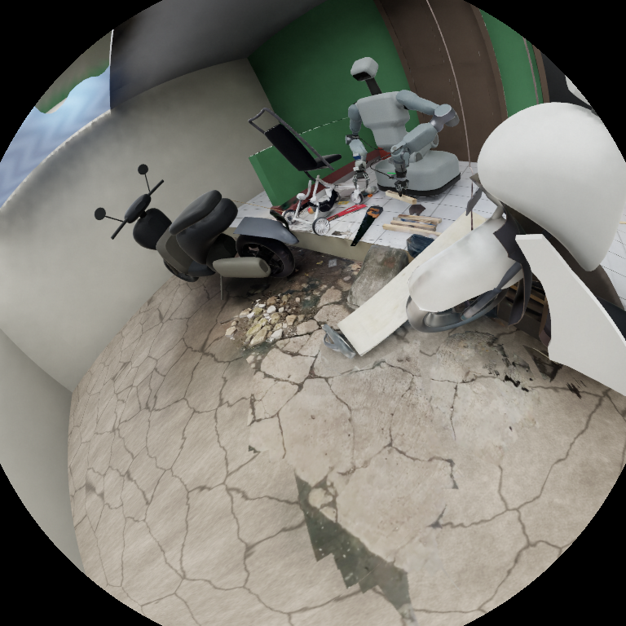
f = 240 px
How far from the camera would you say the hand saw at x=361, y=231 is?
The depth is 1.42 metres.
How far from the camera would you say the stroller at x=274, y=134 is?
The depth is 1.29 metres.
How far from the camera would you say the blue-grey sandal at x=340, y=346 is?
The depth is 1.03 metres.
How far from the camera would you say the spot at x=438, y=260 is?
The depth is 0.61 metres.
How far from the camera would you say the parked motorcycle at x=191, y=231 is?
The depth is 1.28 metres.
